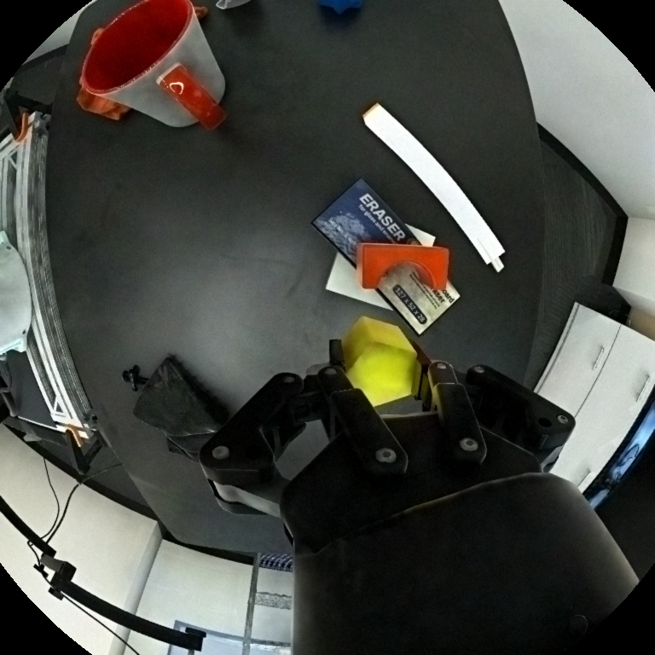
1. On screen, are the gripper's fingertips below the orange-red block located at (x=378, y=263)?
Yes
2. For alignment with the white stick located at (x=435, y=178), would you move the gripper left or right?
Right
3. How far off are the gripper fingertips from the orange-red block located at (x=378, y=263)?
About 57 millimetres
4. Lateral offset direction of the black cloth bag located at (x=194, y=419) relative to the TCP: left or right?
Left
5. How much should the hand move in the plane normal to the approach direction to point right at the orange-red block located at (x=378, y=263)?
7 millimetres to the right; 51 millimetres up
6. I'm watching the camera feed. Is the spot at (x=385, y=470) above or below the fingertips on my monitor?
Below
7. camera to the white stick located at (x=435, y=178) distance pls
About 213 millimetres
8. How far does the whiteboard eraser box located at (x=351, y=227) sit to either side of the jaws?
8 millimetres to the left
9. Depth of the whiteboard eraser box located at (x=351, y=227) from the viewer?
About 193 millimetres
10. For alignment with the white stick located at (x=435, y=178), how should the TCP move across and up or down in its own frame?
73 millimetres to the right; 125 millimetres up
